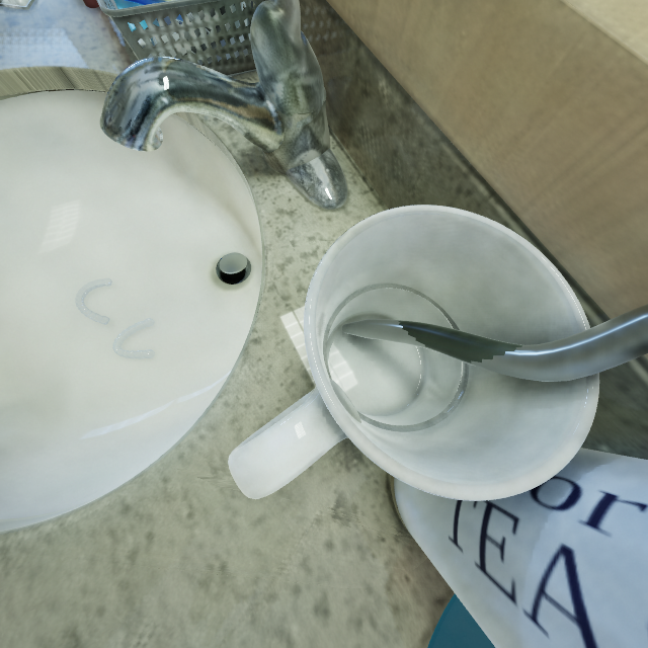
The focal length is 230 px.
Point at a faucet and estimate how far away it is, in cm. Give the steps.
Position in the image: (292, 86)
Edge pixels: (257, 72), (314, 53)
Size in pixels = √((314 − 257)² + (72 − 53)²) = 60 px
Physical size ≈ 4.3 cm
Depth = focal length × physical size / size in pixels = 230 × 4.3 / 60 = 16.5 cm
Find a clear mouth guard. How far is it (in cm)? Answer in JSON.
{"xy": [141, 326], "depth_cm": 30.1}
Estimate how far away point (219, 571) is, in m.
0.133
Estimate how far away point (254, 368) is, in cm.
16.8
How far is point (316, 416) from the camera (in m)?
0.073
